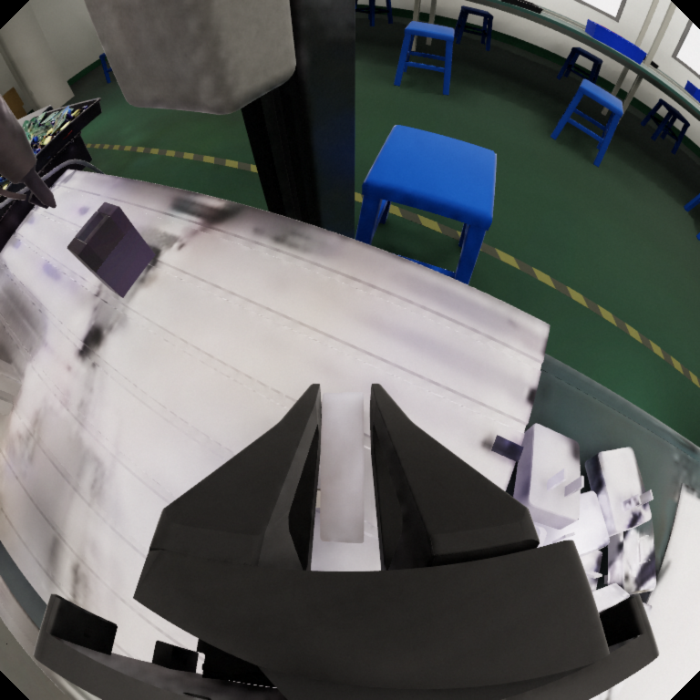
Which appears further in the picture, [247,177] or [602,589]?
[247,177]

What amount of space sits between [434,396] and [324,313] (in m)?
0.070

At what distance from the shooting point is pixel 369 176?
0.667 meters

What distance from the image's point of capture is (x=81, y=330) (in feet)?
0.545

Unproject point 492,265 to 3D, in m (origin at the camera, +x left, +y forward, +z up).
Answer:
(-0.528, 1.104, 0.312)

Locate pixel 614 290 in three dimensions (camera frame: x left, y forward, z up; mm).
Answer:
(-1152, 1080, 260)

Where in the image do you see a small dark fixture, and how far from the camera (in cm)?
(108, 229), 14.0 cm

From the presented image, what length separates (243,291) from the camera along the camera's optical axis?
173 millimetres

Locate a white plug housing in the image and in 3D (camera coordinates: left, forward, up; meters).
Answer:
(344, 458), at (0.002, 0.105, -0.036)

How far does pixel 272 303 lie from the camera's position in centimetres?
17.0

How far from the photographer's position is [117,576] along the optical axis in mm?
114

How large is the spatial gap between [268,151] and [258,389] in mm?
362

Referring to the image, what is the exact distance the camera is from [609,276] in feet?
3.626

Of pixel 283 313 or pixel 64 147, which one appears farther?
pixel 64 147

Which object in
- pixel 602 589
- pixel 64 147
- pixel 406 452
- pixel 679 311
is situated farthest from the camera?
pixel 679 311

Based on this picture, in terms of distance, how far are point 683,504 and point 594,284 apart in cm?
127.4

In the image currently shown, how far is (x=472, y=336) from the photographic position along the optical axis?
16.4cm

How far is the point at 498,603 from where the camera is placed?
32mm

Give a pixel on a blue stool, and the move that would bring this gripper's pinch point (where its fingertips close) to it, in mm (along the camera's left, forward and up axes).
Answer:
(467, 167), offset (-290, 564, 466)

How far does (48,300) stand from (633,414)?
45.4cm
